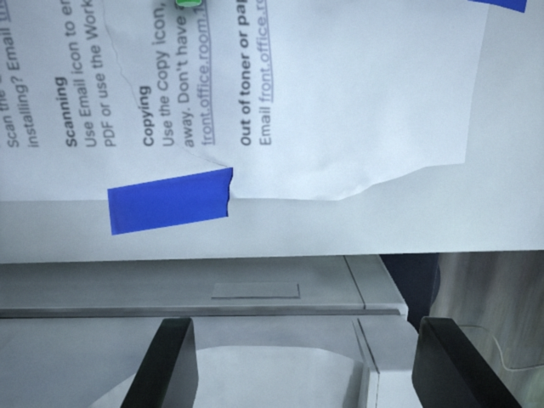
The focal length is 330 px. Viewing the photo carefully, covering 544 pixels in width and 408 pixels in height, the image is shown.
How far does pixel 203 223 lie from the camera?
0.167 metres

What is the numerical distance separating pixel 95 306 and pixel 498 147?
208 millimetres

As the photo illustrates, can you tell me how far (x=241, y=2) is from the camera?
0.439 feet

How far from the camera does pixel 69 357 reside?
141 mm

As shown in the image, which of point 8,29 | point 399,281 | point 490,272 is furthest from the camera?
point 490,272

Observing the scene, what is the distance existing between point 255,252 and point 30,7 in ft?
0.464

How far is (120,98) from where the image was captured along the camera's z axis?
0.480ft

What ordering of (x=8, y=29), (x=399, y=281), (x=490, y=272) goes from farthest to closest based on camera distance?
(x=490, y=272) > (x=399, y=281) > (x=8, y=29)

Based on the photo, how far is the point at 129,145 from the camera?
6.04 inches

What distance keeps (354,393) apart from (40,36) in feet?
0.657

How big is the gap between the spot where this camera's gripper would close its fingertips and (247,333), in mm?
69

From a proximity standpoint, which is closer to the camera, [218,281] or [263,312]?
[263,312]

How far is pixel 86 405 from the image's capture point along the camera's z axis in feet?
0.393

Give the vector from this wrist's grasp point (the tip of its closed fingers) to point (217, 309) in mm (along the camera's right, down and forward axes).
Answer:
(-36, 17, 77)

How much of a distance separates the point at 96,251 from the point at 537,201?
221 mm

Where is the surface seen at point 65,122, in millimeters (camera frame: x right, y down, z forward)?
(-93, -36, 150)

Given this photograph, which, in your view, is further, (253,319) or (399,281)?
(399,281)

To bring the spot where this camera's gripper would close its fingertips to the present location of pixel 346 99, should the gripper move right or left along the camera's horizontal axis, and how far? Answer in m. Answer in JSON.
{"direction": "right", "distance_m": 0.024}

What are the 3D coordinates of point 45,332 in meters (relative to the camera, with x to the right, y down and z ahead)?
(-0.104, 0.059, 0.154)

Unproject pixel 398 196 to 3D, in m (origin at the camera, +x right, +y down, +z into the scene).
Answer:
(0.061, -0.004, 0.162)

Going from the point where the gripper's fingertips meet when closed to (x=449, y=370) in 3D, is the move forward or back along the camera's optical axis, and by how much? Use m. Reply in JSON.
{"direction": "back", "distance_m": 0.020}

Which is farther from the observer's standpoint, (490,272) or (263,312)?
(490,272)

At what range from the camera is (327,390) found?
0.151m

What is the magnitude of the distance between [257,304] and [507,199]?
13.3 centimetres

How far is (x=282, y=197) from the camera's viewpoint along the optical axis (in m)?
0.160

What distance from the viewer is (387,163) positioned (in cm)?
15.3

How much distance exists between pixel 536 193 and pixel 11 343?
0.830 feet
